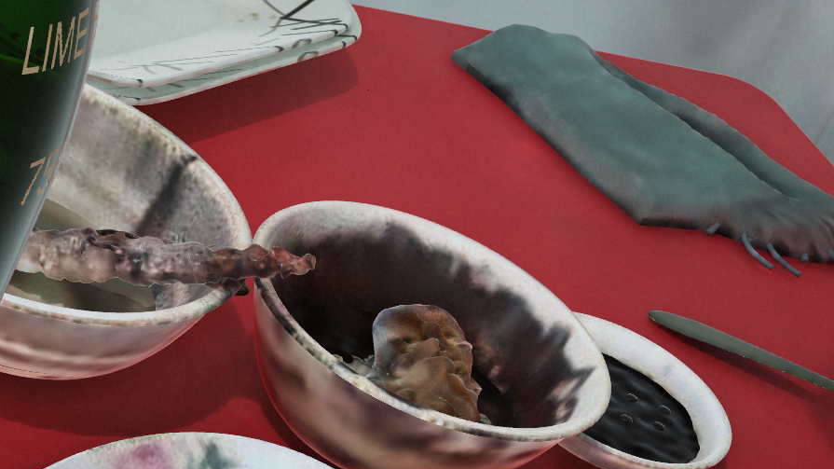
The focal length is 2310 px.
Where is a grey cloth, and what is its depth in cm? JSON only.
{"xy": [659, 139], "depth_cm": 103.1}
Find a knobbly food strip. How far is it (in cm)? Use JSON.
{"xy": [70, 248], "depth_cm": 71.8}
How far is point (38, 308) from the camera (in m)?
0.660
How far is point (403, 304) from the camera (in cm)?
80.4
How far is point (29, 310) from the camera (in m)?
0.658
